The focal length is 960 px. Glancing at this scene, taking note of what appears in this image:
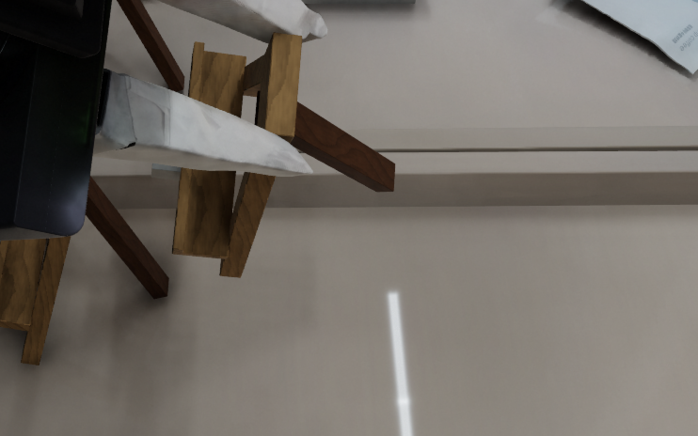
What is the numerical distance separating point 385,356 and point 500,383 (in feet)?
0.195

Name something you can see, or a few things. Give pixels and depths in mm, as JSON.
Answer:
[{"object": "easel", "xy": [281, 110], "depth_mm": 285}, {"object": "white flat packet", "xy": [683, 23], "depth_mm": 643}]

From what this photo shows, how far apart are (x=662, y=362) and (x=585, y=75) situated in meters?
0.212

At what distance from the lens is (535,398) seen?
0.478 metres

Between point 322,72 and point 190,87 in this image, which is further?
point 322,72

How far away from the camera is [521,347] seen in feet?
1.629

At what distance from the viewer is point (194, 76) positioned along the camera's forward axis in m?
0.369

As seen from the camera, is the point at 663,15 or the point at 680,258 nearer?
the point at 680,258

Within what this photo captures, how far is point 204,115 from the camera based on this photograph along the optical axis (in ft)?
0.843

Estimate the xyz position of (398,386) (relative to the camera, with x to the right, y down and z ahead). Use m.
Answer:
(0.025, 0.084, 0.478)

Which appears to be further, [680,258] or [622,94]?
[622,94]

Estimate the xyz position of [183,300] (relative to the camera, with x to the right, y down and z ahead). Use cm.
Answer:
(-8.7, 4.3, 50.4)

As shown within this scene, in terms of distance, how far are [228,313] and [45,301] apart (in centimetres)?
9.5

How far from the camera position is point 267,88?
28.8 centimetres

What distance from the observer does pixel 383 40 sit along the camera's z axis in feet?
2.094

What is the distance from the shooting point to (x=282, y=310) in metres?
0.503

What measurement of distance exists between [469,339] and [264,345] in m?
0.106

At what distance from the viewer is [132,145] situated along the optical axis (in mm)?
237
